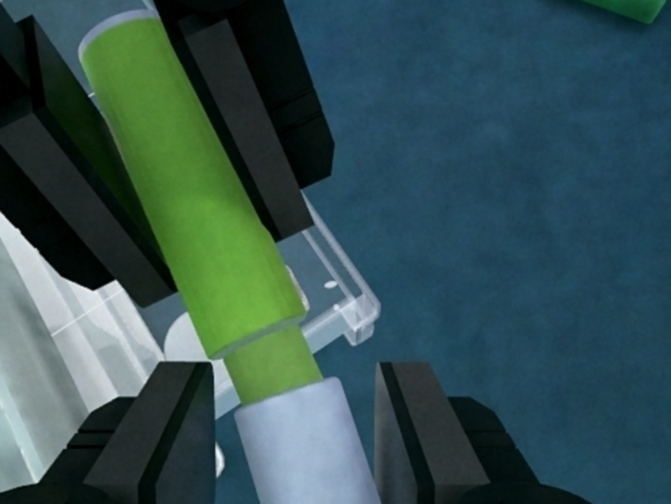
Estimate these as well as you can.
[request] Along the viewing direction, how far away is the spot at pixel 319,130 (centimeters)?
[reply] ~10.1 centimeters
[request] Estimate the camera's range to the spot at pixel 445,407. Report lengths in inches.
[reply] ~3.4 inches
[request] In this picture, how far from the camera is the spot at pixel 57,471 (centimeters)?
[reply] ~7.9 centimeters
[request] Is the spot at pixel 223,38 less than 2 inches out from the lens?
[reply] no
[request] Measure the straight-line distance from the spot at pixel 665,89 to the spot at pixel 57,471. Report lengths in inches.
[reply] ~16.8 inches
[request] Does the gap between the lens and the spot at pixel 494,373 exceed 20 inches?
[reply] no
